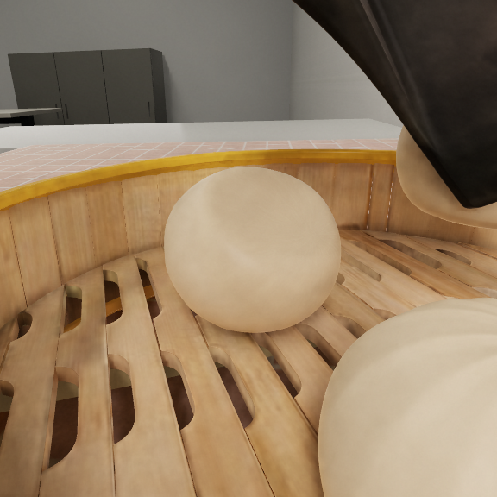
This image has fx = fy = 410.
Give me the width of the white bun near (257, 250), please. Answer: Something like 4.8 cm.
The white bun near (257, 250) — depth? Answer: 10.1 cm, roughly.
